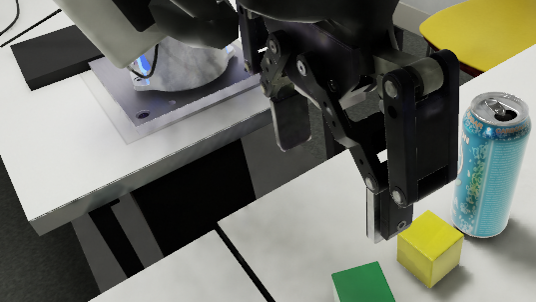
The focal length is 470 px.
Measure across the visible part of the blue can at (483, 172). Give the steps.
Physical size ≈ 16.8 cm
Opposite edges: (468, 234), (505, 92)
Apparent size = √((505 − 468)² + (234 − 92)²) = 147 px
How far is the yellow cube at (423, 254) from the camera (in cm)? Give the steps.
Physical size ≈ 6.8 cm
Opposite edges: (409, 271), (449, 224)
Apparent size = √((449 − 409)² + (271 − 224)²) = 62 px
Distance from the camera = focal length × physical size ÷ apparent size = 470 × 6.8 ÷ 62 = 51.5 cm
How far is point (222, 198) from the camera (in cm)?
82.6
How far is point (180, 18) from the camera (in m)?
0.069
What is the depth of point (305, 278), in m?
0.521
